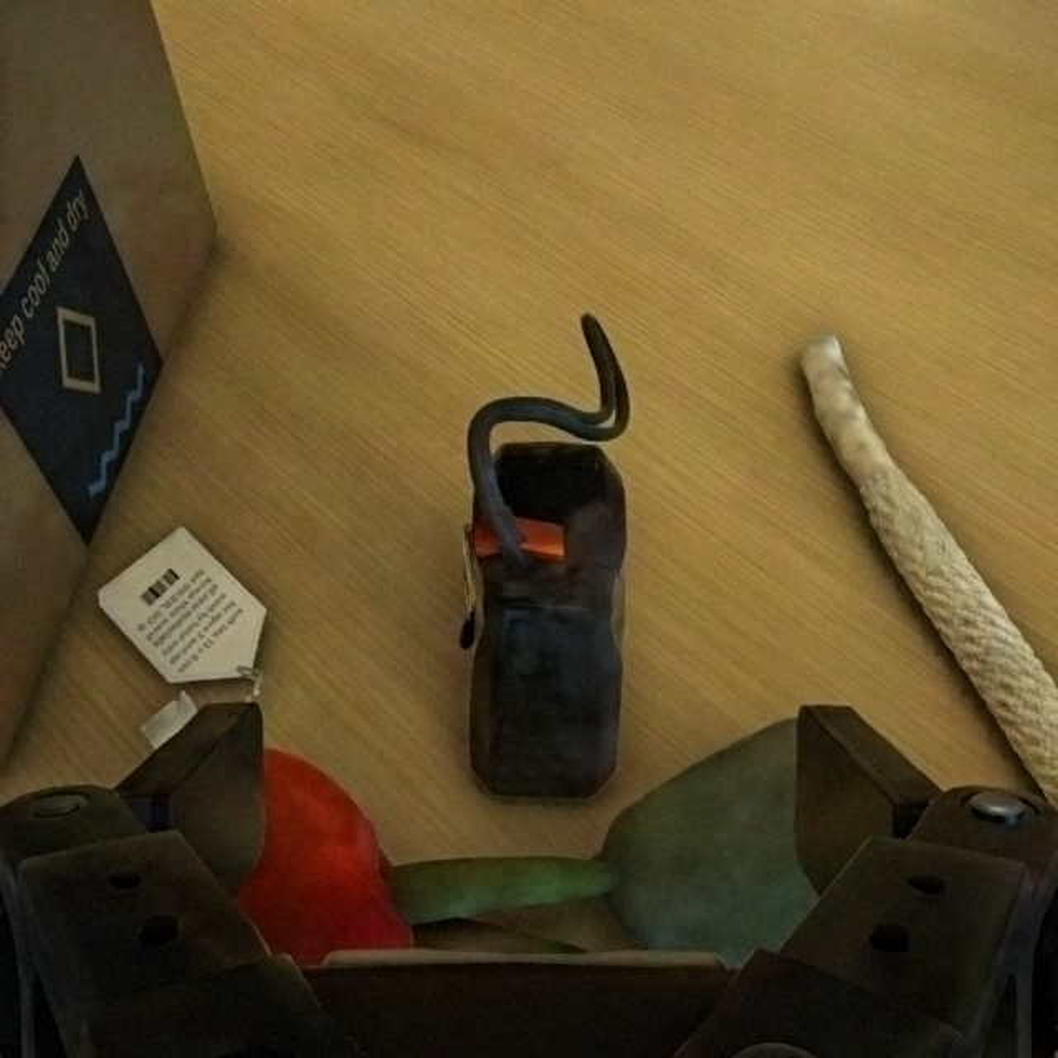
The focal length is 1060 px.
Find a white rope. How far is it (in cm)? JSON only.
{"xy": [881, 483], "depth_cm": 29.9}
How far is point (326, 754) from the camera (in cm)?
26.9
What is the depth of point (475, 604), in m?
0.236
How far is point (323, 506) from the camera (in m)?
0.313
